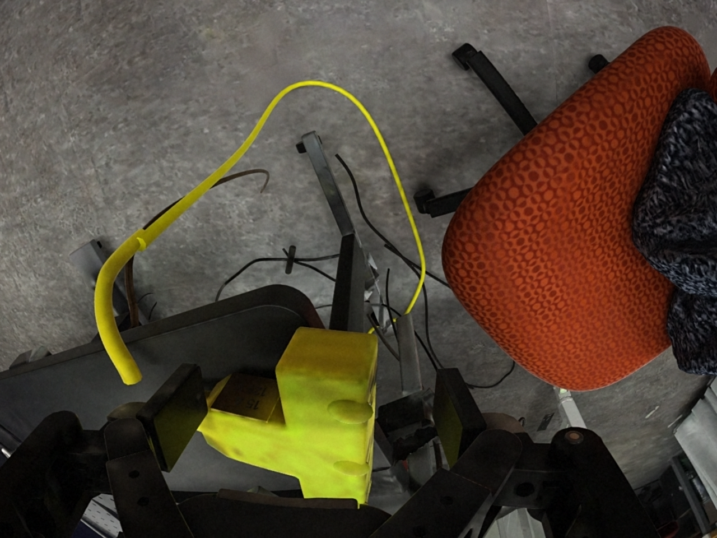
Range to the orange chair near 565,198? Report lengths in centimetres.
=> around 37.3 cm
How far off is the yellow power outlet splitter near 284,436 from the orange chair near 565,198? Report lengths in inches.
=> around 15.4 in
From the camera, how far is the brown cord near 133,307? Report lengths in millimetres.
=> around 201 mm
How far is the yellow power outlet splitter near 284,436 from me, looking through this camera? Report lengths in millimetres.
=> around 134 mm
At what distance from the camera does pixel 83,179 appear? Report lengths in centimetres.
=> around 87.5 cm
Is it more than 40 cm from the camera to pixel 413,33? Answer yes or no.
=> yes
